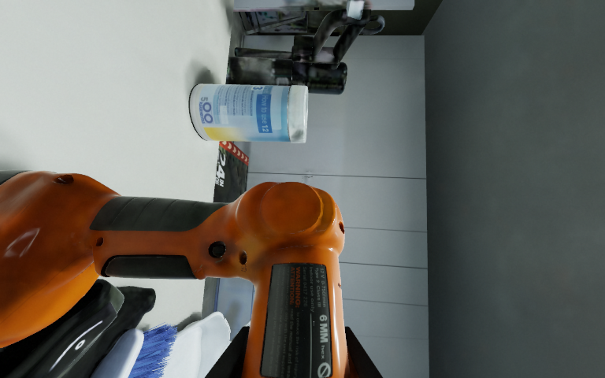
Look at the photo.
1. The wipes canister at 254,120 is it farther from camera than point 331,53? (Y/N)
N
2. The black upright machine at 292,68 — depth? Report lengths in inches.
19.8
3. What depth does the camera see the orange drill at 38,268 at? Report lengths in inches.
4.3
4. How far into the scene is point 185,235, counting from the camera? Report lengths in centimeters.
11.8
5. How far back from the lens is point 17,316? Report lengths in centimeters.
10.7
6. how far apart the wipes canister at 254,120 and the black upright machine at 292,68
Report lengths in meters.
0.269
